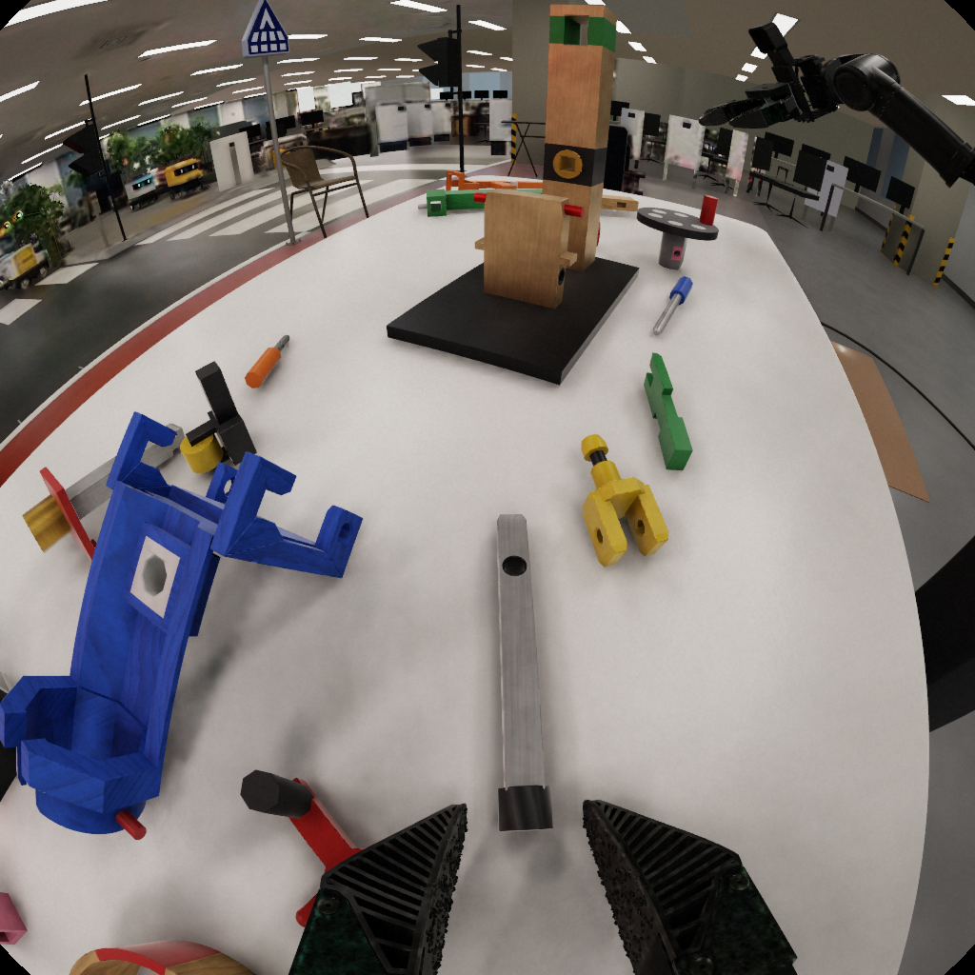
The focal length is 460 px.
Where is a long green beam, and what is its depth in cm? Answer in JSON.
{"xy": [455, 200], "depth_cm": 56.0}
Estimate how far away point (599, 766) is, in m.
0.133
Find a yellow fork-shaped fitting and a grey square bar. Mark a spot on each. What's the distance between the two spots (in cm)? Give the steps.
Yellow fork-shaped fitting: at (611, 507), depth ≈ 18.2 cm
Grey square bar: at (524, 738), depth ≈ 12.8 cm
Gap in the image plane ≈ 8.0 cm
Depth gap = 18.2 − 12.8 = 5.4 cm
Distance = √(gap in the image plane² + depth gap²) = √(8.0² + 5.4²) = 9.7 cm
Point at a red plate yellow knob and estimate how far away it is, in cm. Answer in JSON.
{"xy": [71, 507], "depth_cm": 15.7}
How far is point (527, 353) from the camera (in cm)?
27.7
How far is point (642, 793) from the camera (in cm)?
12.5
